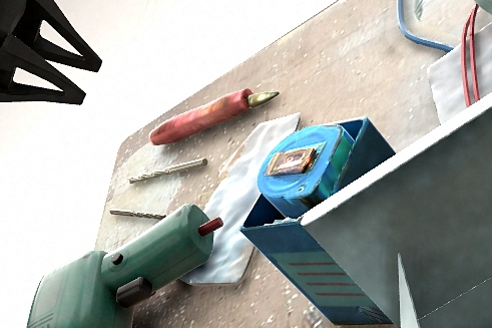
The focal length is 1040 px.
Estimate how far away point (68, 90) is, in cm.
86.7
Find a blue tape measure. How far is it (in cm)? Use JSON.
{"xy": [286, 168], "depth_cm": 56.0}
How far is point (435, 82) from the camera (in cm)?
70.4
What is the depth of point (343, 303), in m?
0.598
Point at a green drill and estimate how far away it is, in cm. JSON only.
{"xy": [94, 320], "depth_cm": 71.8}
